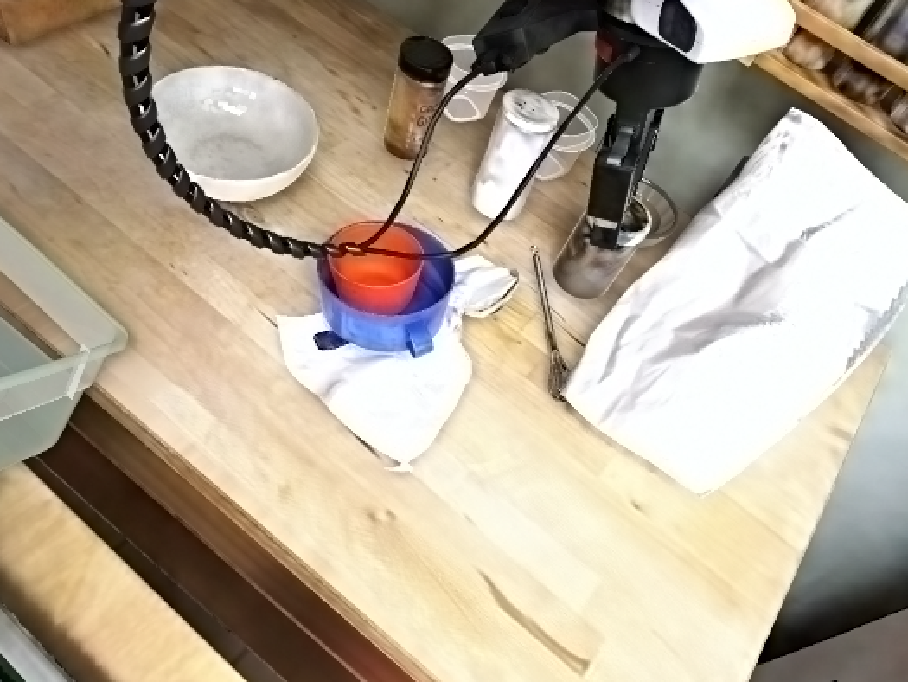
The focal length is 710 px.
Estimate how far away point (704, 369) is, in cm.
49.7
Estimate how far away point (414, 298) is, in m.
0.59
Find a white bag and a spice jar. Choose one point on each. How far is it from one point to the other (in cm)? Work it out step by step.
White bag: pixel (734, 364), depth ≈ 49.4 cm
Spice jar: pixel (898, 19), depth ≈ 47.8 cm
Gap across the image ≈ 25.4 cm
Depth gap = 49.4 − 47.8 = 1.6 cm
Straight-line distance = √(gap across the image² + depth gap²) = √(25.4² + 1.6²) = 25.5 cm
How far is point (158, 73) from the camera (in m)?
0.68
